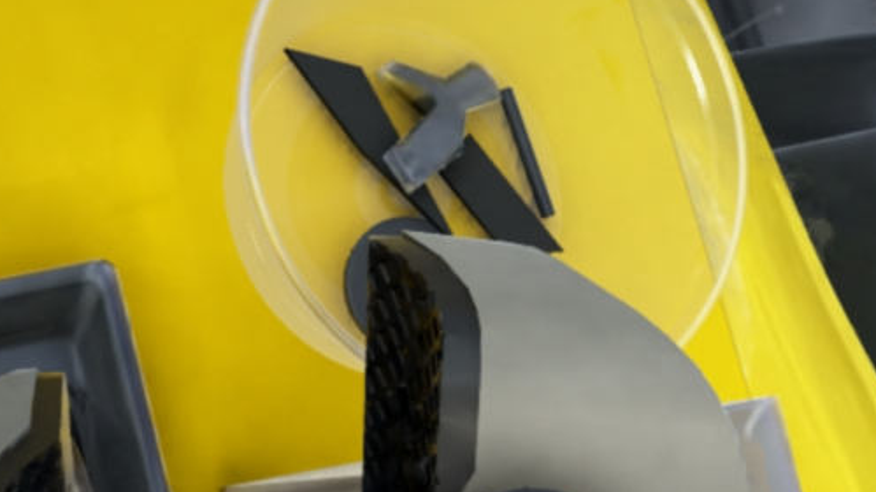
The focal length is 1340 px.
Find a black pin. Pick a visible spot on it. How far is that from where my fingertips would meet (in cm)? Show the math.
Where the fingertips would meet: at (225, 417), depth ≈ 13.4 cm
Black pin: at (524, 136), depth ≈ 39.0 cm
Ahead = object depth − fingertip depth = 39.0 − 13.4 = 25.6 cm
Right of the fingertips ≈ 7.3 cm
Down from the fingertips ≈ -6.8 cm
Total distance = √(ahead² + right² + down²) = √(25.6² + 7.3² + (-6.8)²) = 27.5 cm
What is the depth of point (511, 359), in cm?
8.7
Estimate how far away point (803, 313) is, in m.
0.483
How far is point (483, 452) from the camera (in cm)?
8.6
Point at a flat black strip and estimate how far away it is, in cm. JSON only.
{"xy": [378, 136], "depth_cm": 37.4}
